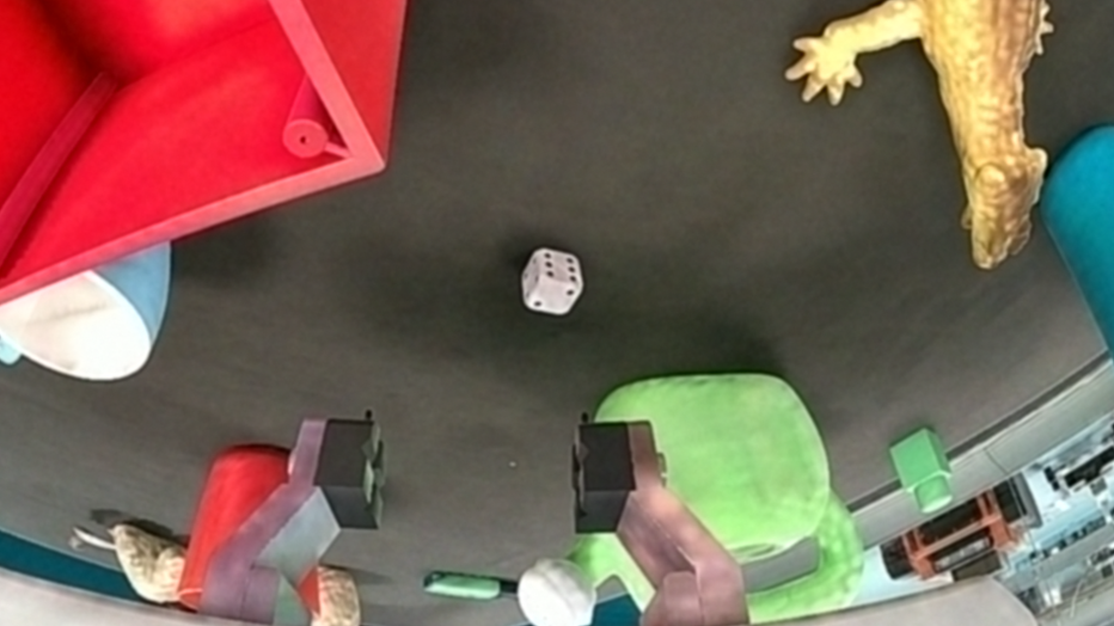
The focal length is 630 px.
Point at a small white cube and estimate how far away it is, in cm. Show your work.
Location: (551, 276)
Edge pixels: (545, 311), (558, 252)
Span in pixels = √((558 − 545)² + (311 − 252)²) = 60 px
Real span ≈ 2.1 cm
Distance = focal length × real span ÷ span in pixels = 630 × 2.1 ÷ 60 = 22.1 cm
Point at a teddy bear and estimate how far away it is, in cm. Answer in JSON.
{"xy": [148, 578], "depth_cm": 39.6}
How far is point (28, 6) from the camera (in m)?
0.12
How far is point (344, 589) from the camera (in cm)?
46.7
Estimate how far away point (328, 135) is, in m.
0.09
